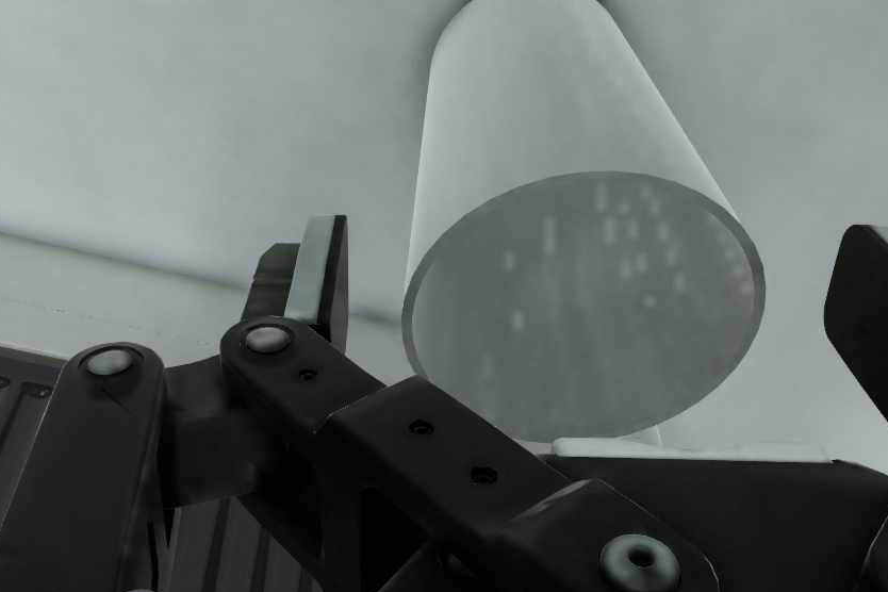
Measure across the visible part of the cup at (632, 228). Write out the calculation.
True size ≈ 6.1 cm
Opposite edges: (414, 203), (753, 243)
Size in pixels = √((753 − 414)² + (243 − 203)²) = 341 px
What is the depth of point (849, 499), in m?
0.10
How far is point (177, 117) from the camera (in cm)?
25.4
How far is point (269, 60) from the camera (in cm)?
24.3
